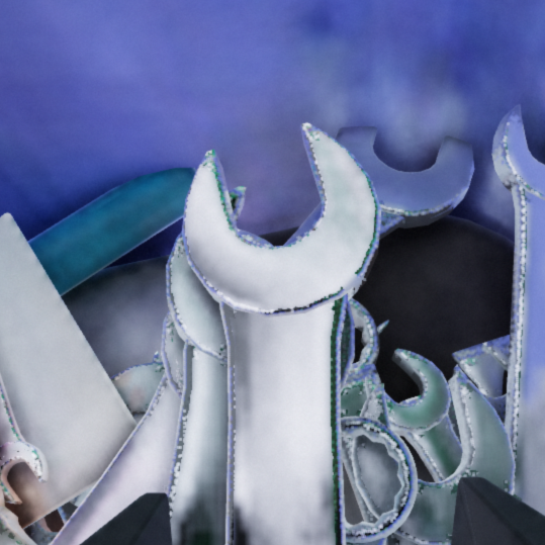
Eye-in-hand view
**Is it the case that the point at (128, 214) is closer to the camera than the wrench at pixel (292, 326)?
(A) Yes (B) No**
(B) No

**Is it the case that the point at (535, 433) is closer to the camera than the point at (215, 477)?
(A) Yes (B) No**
(B) No

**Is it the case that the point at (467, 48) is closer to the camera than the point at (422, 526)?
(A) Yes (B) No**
(B) No

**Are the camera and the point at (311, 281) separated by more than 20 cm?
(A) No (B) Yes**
(A) No

